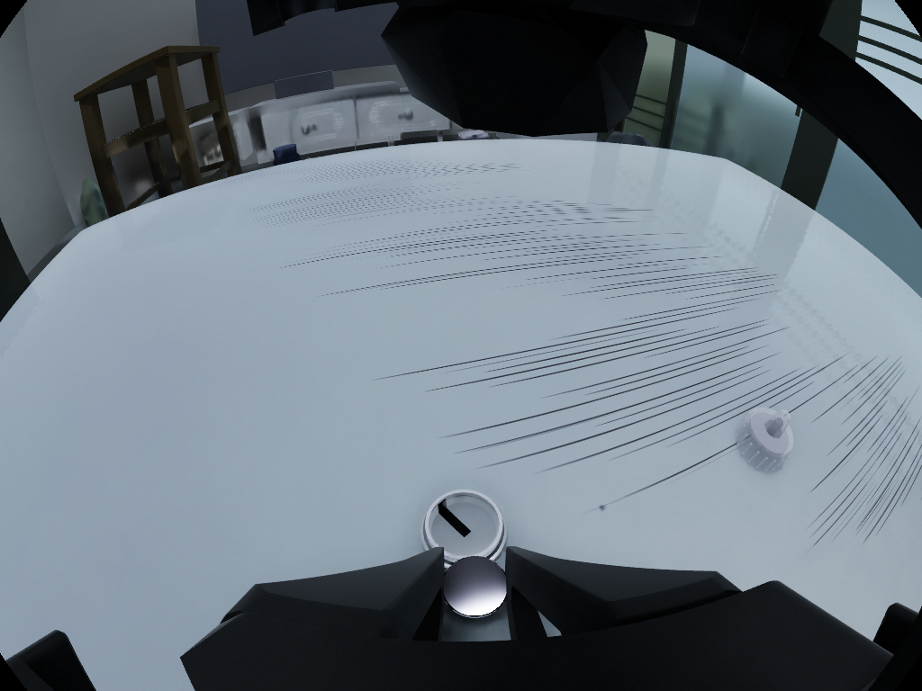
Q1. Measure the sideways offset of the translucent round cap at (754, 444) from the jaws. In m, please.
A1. right 0.125 m

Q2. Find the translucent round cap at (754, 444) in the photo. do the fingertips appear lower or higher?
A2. lower

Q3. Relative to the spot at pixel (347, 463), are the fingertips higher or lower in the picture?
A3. lower

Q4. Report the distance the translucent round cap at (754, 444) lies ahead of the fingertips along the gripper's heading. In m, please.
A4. 0.026 m

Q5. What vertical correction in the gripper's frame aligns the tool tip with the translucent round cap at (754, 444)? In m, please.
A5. up 0.024 m

